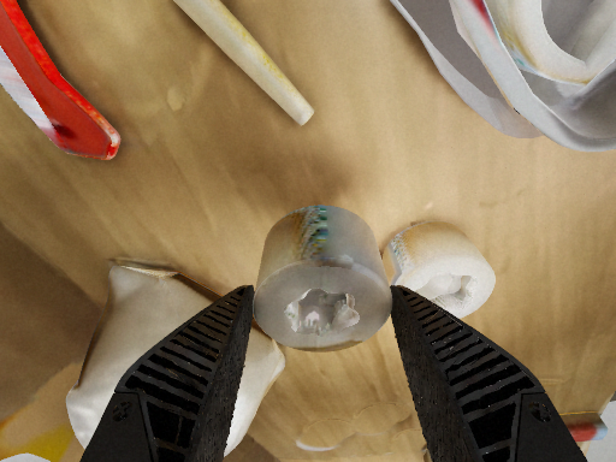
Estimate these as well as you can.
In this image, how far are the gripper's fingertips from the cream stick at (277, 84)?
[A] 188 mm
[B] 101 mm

[B] 101 mm

